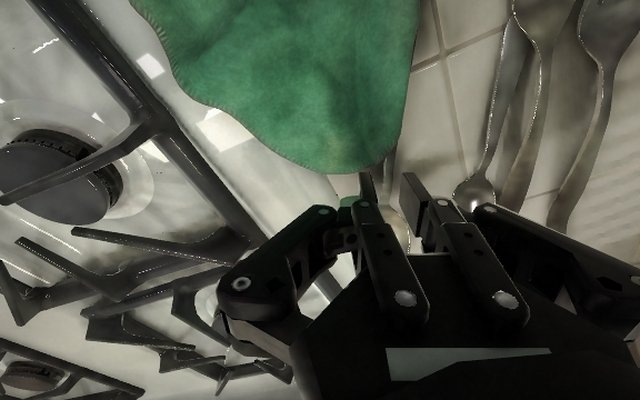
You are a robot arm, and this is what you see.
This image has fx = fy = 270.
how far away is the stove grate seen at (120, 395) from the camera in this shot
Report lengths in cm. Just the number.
45.6
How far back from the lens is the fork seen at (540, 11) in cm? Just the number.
11.1
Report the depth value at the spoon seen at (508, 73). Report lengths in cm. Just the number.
12.6
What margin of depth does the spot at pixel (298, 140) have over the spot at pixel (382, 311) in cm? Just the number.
7.9
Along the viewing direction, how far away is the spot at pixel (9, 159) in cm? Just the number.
17.9
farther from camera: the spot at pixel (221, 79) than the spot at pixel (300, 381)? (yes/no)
Yes.
